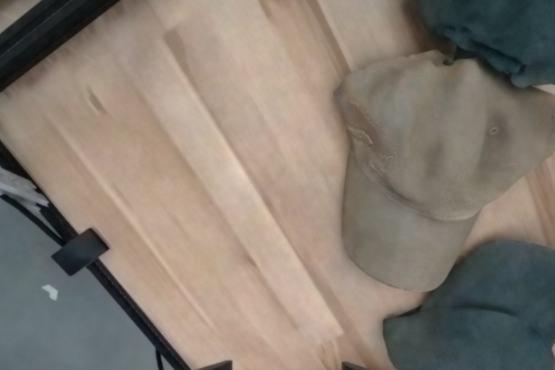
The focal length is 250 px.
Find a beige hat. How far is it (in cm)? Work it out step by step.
Location: (476, 137)
Endpoints: (342, 79), (485, 205)
Size in the image = sqrt((485 - 342)**2 + (205 - 79)**2) = 191 px
Real size ~ 15.9 cm
Depth = focal length * real size / size in the image = 250 * 15.9 / 191 = 20.8 cm
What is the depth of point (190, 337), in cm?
31.4
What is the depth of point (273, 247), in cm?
28.6
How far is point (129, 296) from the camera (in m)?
0.299
